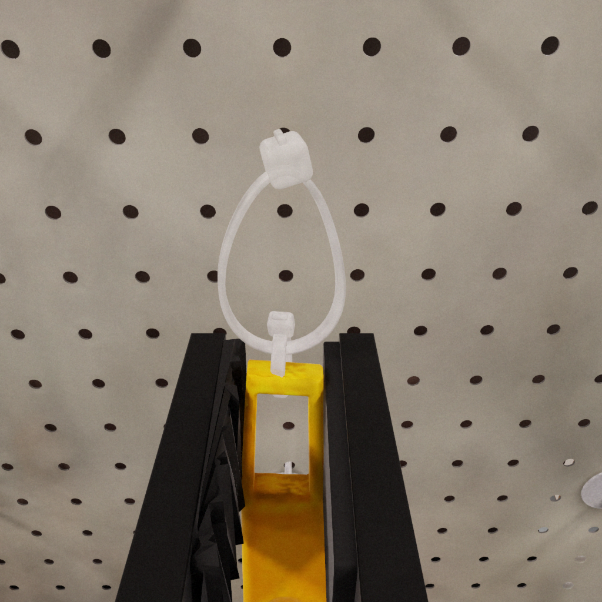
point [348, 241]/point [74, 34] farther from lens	point [348, 241]
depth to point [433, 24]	19 centimetres
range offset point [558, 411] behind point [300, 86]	9 centimetres
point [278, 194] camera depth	22 centimetres
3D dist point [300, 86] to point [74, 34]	7 centimetres
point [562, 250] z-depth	24 centimetres
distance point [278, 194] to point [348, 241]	3 centimetres
